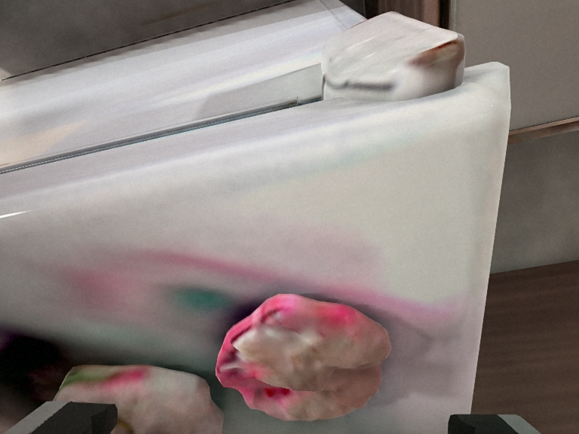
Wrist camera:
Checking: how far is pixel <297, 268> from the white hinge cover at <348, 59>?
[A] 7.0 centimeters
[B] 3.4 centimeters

A

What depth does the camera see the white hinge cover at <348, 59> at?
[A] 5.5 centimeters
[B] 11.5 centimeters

B

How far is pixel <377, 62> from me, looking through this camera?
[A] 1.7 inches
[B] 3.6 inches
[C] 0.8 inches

B

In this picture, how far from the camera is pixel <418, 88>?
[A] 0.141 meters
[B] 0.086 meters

B

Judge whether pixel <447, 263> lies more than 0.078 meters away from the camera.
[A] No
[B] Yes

B

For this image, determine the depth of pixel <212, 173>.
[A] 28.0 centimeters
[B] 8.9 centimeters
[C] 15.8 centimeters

B

